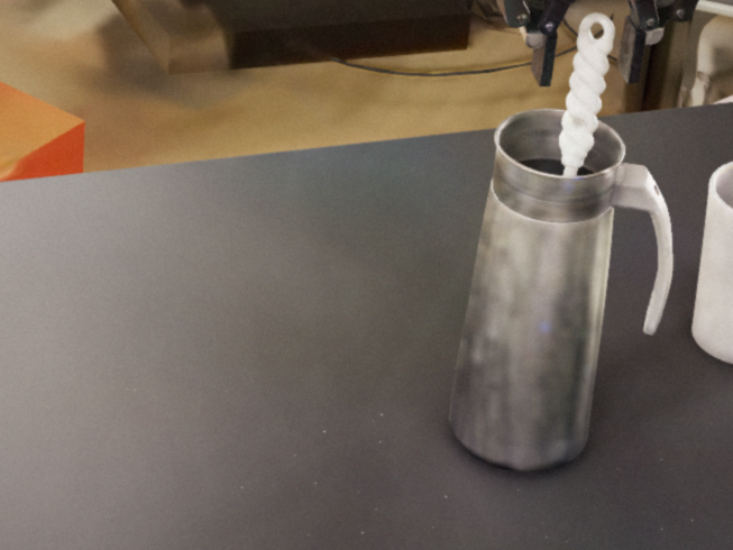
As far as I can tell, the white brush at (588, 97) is 1.68 m from the camera.
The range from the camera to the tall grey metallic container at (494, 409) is 1.82 m.
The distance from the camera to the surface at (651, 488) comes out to 1.84 m.
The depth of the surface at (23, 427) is 1.83 m.
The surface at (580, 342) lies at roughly 1.80 m from the camera.
